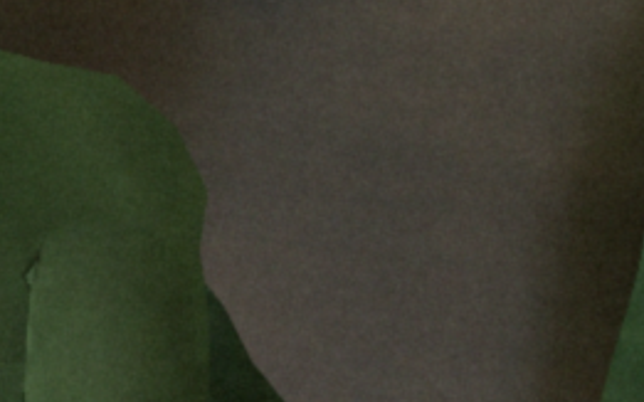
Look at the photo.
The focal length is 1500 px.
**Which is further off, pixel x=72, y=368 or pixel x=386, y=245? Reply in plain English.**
Pixel x=386, y=245 is further.

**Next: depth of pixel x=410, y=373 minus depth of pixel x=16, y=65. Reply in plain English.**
Pixel x=410, y=373 is farther by 0.102 m.

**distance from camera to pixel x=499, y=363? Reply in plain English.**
0.186 m from the camera.

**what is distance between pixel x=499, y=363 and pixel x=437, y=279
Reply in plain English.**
Roughly 0.017 m.

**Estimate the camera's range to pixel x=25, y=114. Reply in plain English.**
0.087 m.

